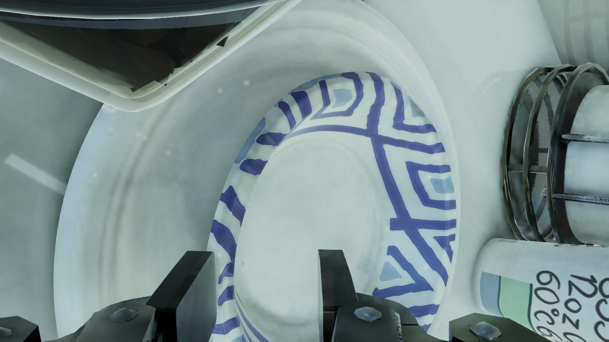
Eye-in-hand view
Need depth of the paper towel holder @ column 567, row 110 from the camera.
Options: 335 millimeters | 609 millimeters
335 millimeters

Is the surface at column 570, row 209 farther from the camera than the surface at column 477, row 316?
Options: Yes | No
Yes

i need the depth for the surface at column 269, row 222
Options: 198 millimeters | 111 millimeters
198 millimeters

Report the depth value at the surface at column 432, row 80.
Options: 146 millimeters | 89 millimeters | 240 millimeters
240 millimeters

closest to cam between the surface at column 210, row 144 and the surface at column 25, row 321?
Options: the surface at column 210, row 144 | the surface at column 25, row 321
the surface at column 25, row 321

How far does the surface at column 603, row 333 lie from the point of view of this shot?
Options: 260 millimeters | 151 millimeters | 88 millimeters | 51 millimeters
260 millimeters

